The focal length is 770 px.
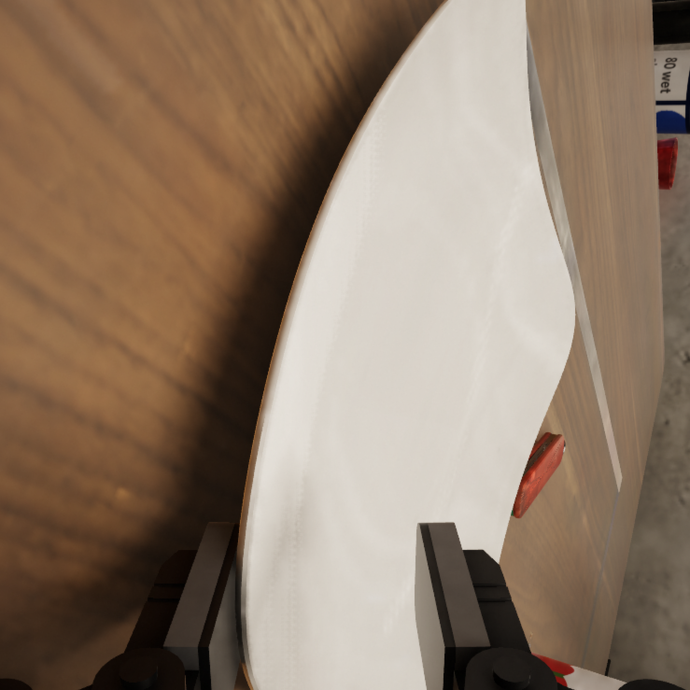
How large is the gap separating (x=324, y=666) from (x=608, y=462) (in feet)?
1.843

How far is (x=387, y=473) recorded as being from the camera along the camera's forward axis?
0.235m

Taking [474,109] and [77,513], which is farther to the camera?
[474,109]

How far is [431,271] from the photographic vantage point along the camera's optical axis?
0.246 m

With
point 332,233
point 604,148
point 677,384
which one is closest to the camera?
point 332,233

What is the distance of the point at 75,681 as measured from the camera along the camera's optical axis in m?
0.137

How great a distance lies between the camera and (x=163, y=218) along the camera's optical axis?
0.141 m

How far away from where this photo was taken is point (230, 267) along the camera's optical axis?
0.527 ft

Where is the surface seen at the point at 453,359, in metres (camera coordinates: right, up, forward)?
(0.039, -0.005, 0.275)

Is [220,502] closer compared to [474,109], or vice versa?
[220,502]

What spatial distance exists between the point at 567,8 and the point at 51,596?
350 mm

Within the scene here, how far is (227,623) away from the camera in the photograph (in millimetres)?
125

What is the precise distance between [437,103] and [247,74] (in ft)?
0.235

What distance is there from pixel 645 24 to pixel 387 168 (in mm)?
470

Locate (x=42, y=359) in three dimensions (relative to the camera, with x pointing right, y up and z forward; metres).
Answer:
(-0.048, -0.002, 0.121)

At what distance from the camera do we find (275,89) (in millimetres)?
166

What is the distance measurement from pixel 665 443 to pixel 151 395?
100.6 centimetres

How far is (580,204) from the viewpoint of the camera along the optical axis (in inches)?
17.73

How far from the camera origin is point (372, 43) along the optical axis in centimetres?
20.2

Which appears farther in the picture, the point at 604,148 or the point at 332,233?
the point at 604,148

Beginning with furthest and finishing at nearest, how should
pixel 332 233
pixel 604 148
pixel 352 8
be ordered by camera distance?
pixel 604 148, pixel 352 8, pixel 332 233

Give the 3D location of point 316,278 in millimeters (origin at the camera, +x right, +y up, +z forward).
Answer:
(-6, 14, 159)

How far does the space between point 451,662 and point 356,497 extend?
10.6 cm
